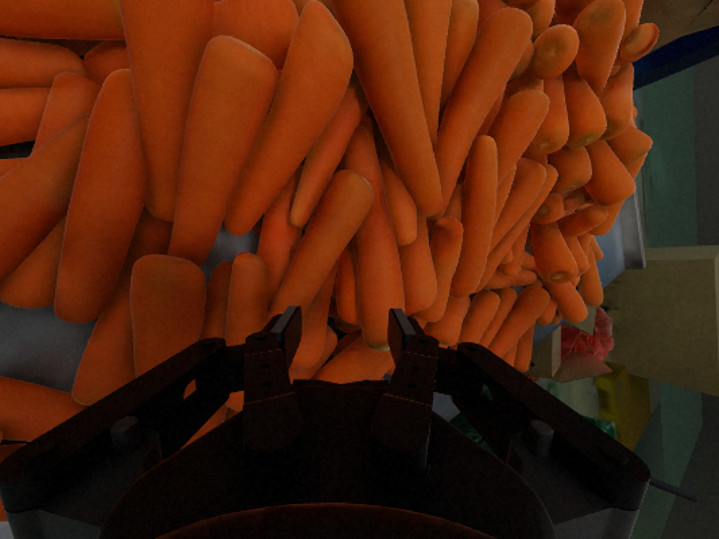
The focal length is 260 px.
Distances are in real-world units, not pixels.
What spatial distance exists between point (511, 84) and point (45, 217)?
1.466 feet

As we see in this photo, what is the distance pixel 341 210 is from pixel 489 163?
0.151 metres

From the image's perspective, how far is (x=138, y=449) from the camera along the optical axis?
0.064 meters

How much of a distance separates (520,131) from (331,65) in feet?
0.634

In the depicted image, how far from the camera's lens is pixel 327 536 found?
0.021 m

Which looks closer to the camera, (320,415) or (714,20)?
(320,415)

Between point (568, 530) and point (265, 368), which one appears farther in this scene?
point (265, 368)

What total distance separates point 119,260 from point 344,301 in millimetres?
178

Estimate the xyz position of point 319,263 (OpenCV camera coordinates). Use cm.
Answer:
(-3.2, -0.5, 20.7)

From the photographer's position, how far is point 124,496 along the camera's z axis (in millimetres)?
48

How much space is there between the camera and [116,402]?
6.9 centimetres

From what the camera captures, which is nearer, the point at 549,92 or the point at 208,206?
the point at 208,206

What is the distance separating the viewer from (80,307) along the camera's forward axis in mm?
186

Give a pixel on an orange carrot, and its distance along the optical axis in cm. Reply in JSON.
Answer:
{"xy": [381, 241], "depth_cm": 21.8}

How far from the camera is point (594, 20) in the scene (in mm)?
253

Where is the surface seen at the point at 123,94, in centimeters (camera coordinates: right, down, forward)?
(-15.0, -11.1, 16.3)

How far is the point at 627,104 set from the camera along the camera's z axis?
328 millimetres

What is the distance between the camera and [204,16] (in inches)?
5.72
